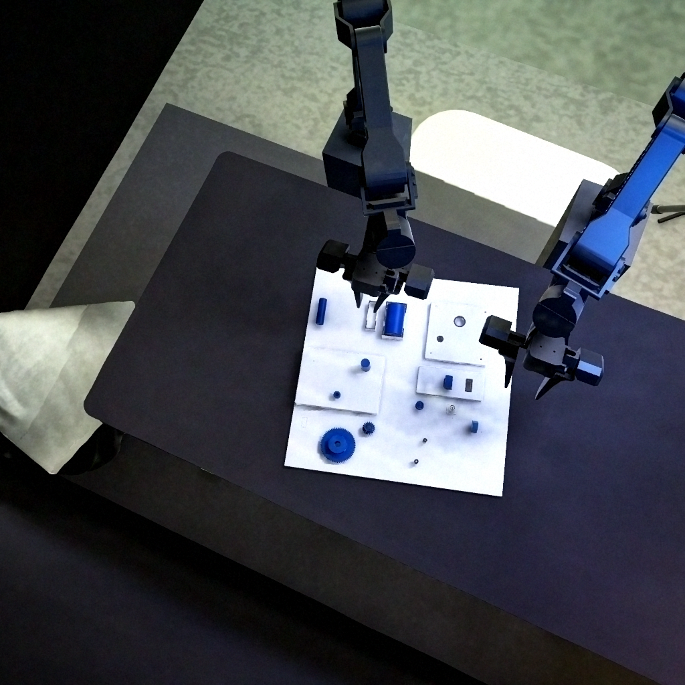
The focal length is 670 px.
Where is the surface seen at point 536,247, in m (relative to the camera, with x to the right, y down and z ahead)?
(0.517, -0.253, 1.794)

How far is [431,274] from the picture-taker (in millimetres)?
1084

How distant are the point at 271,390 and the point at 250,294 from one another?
0.638 feet

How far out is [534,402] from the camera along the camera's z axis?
47.59 inches

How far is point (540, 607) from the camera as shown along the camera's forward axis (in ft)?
3.67

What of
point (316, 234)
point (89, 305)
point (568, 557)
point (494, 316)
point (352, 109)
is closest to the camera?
point (494, 316)

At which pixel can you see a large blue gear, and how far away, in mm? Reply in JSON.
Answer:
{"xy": [328, 443], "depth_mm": 1186}

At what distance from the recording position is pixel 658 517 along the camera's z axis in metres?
1.15

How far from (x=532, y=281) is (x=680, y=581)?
0.57m

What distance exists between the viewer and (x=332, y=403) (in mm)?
1211

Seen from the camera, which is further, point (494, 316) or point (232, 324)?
point (232, 324)

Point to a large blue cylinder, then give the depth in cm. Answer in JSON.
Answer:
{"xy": [394, 322], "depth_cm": 122.2}

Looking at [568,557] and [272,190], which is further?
[272,190]

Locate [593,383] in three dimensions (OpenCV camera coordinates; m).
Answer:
(0.371, 0.061, 0.999)

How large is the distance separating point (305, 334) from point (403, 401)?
8.75 inches

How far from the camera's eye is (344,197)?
1338 millimetres

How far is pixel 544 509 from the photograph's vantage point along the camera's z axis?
116.0cm

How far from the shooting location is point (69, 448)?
1450mm
